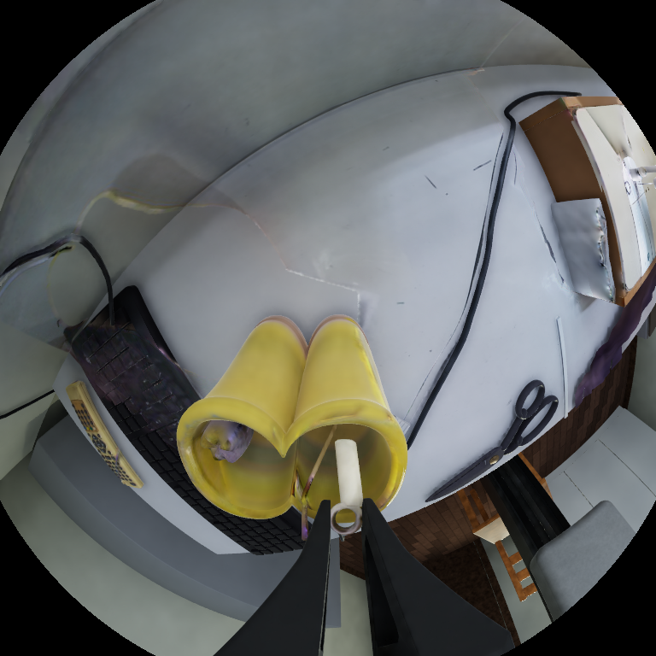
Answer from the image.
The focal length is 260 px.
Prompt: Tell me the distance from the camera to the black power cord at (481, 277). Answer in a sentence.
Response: It's 19.0 centimeters away.

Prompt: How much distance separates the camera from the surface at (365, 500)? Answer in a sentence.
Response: It's roughly 8.1 centimeters from the lens.

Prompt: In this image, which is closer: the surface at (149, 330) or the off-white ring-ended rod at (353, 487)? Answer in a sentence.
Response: I'd say the off-white ring-ended rod at (353, 487).

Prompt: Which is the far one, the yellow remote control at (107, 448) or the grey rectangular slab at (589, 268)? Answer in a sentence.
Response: The yellow remote control sits farther back.

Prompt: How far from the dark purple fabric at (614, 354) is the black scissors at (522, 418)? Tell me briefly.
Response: 21.5 centimeters or so.

